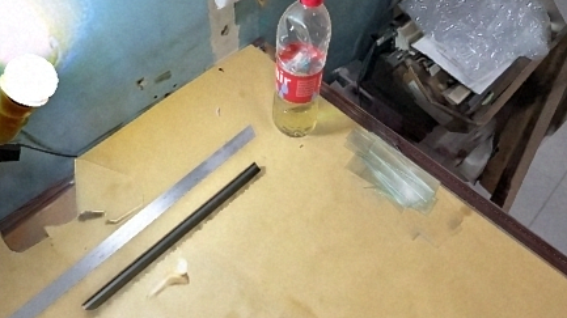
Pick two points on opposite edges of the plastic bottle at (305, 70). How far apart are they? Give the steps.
Actual size ≈ 7.4 cm
Opposite edges: (276, 65), (322, 73)
Apparent size = √((322 − 276)² + (73 − 65)²) = 47 px
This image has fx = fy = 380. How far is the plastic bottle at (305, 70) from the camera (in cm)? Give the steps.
Distance = focal length × actual size ÷ apparent size = 380 × 7.4 ÷ 47 = 59.8 cm
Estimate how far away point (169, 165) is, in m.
0.708
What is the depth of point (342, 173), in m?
0.707
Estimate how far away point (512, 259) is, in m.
0.628
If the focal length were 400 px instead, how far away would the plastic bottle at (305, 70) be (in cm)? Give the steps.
Distance = focal length × actual size ÷ apparent size = 400 × 7.4 ÷ 47 = 63.0 cm
